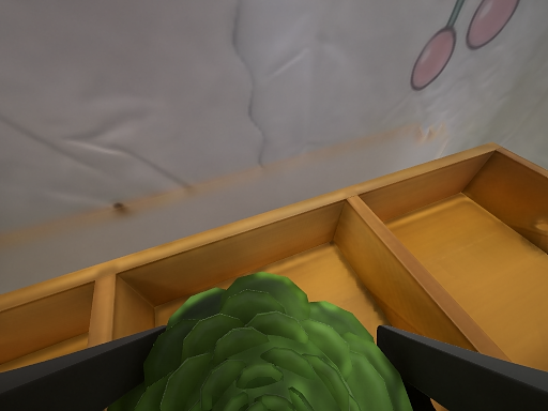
> Does the spot at (295, 230) or the spot at (455, 215) sit farther from the camera?
The spot at (455, 215)
> Does the spot at (396, 233) or the spot at (269, 278) sit farther from the camera?
The spot at (396, 233)
> Does the spot at (400, 283) or the spot at (318, 238) sit farther from the camera?
The spot at (318, 238)
> Camera distance of the spot at (481, 325) (millimetres)? Spell it out.
One hundred twenty-eight millimetres
> how far the spot at (400, 283) from the spot at (481, 325)
Use millimetres. Spell it out.
Sixty-four millimetres
> how far away is the spot at (396, 233) from the spot at (318, 238)
Use millimetres. Spell it out.
Sixty-three millimetres
